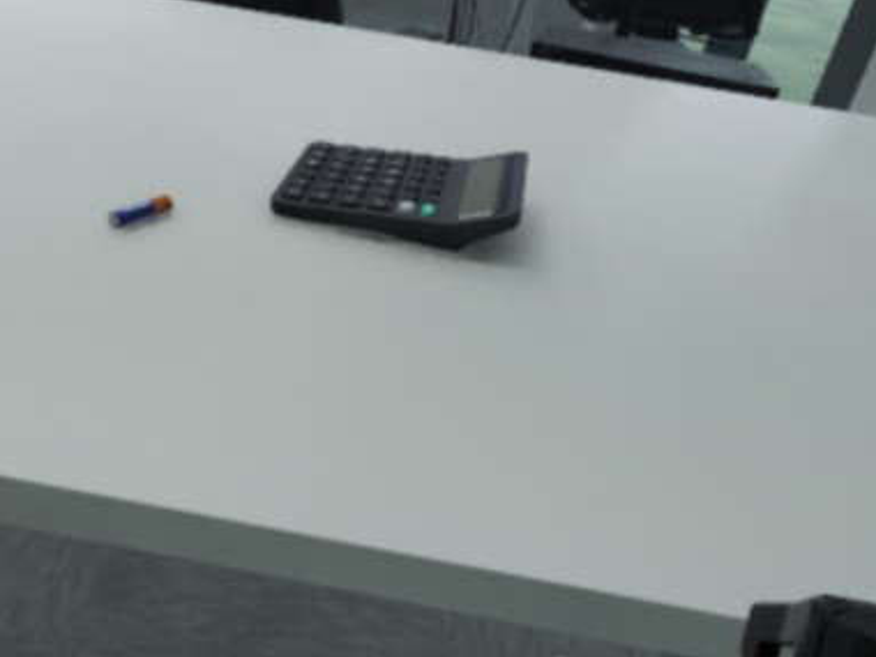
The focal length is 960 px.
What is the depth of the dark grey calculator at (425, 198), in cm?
59.4
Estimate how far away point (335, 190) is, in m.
0.612
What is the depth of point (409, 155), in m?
0.670
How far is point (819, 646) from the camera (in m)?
0.180
